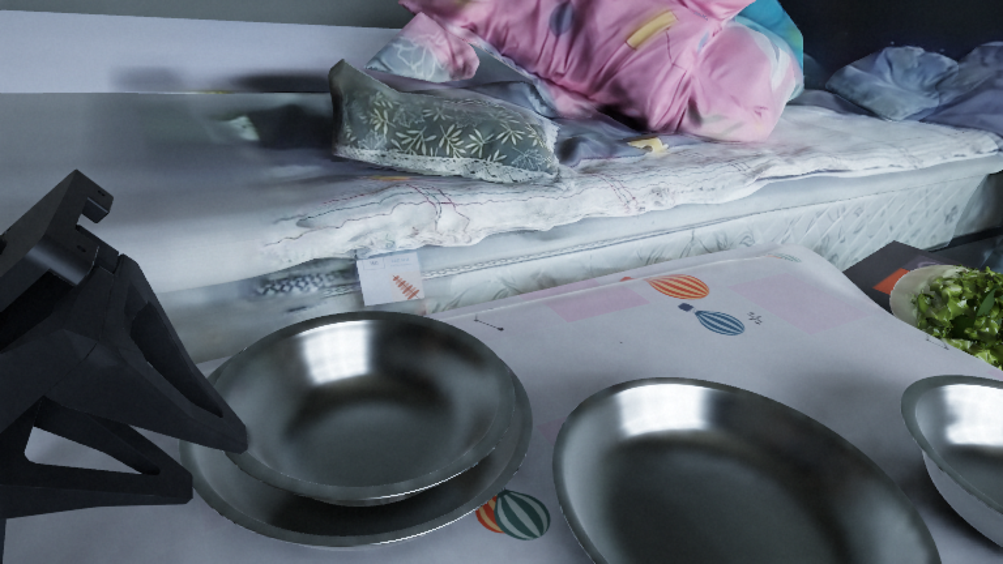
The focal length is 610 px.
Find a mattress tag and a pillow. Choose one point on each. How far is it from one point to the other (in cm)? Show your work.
Mattress tag: pixel (401, 269), depth ≈ 53.3 cm
Pillow: pixel (384, 118), depth ≈ 65.5 cm
Difference across the image ≈ 17.0 cm
Depth difference = 65.5 - 53.3 = 12.2 cm
Distance = sqrt(difference across the image^2 + depth difference^2) = sqrt(17.0^2 + 12.2^2) = 20.9 cm
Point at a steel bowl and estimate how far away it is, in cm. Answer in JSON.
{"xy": [357, 430], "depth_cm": 36.5}
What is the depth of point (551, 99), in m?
0.993
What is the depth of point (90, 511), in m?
0.317
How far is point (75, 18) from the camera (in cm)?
144.5
